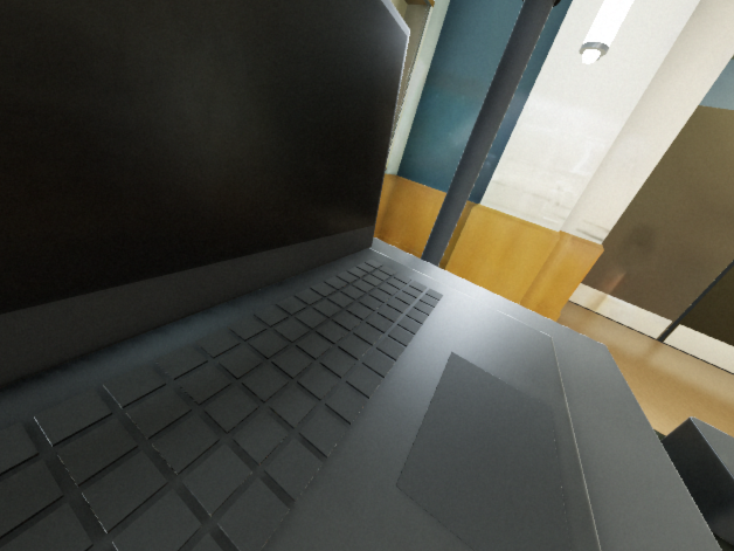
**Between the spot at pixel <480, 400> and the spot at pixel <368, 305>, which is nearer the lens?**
The spot at pixel <480, 400>

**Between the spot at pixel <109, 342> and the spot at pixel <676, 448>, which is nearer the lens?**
The spot at pixel <109, 342>

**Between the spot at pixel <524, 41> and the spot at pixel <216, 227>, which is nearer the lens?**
The spot at pixel <216, 227>

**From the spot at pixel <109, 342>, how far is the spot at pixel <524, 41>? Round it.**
Around 47 centimeters

